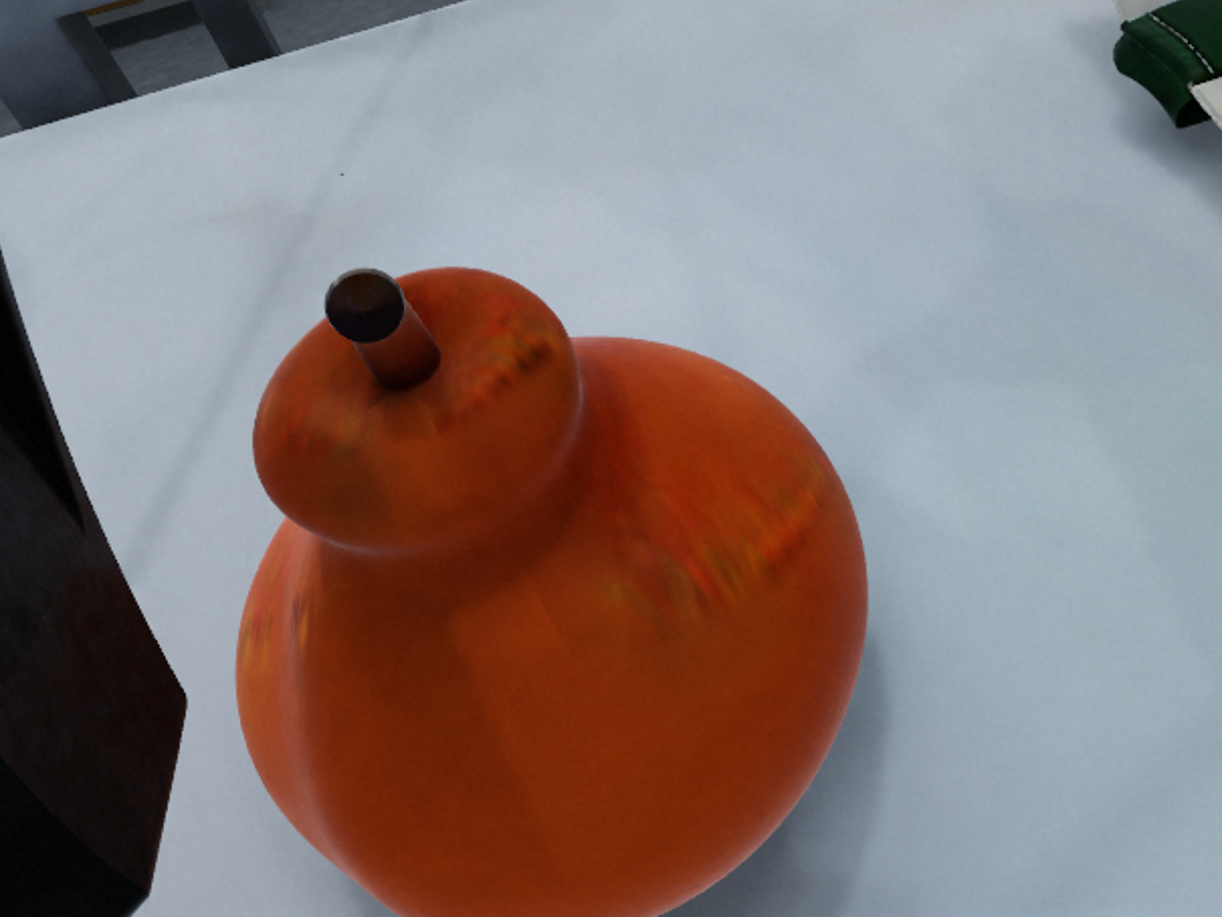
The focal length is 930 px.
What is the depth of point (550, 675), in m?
0.090
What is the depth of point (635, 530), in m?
0.098
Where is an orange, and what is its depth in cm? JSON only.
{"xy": [520, 709], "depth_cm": 9.0}
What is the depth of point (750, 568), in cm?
10.1
